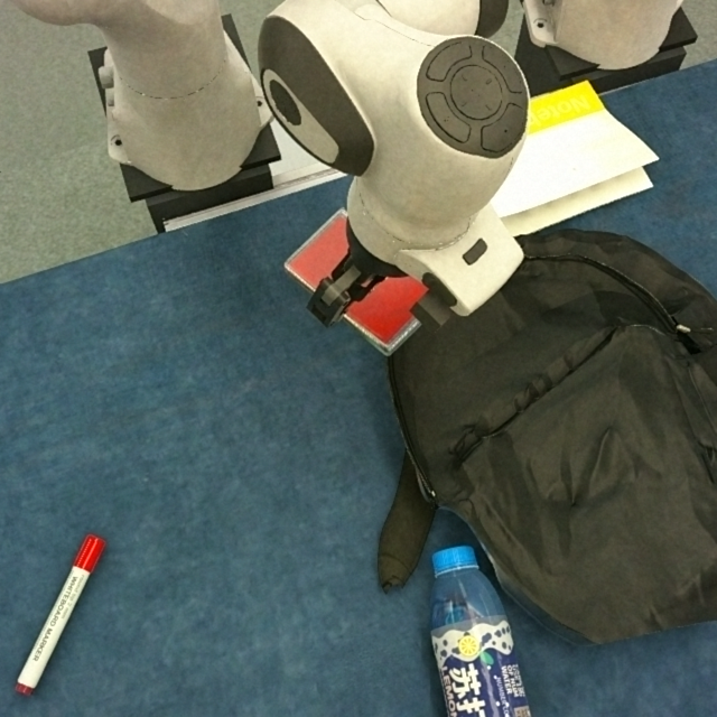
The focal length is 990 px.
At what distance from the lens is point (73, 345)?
1.009 meters

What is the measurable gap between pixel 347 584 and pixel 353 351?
23.3 centimetres

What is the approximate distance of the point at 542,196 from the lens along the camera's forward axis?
1020mm

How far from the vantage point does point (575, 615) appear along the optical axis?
0.835 m

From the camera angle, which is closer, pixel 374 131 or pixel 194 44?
pixel 374 131

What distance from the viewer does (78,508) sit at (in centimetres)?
94.7

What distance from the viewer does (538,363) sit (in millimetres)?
939

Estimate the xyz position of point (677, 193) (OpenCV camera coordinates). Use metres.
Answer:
(0.345, -0.179, 1.072)

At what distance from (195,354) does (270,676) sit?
1.059 ft

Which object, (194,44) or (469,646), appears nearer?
(469,646)

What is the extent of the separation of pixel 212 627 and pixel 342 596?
12.2 cm

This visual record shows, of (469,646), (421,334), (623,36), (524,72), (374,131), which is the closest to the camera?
(374,131)

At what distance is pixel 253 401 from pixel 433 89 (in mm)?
500

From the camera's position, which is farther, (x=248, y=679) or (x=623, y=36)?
(x=623, y=36)

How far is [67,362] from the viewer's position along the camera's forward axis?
3.287 feet

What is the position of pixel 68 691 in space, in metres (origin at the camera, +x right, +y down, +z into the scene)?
(-0.259, 0.298, 0.886)

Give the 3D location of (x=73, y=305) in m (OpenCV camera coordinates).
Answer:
(-0.295, -0.055, 1.025)

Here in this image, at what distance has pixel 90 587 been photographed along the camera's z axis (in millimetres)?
920

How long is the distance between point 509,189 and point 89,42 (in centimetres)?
134.3

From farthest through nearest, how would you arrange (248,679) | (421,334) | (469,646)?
(421,334) → (248,679) → (469,646)

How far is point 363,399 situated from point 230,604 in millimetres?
235

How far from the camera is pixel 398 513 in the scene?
0.936 metres

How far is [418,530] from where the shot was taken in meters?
0.930
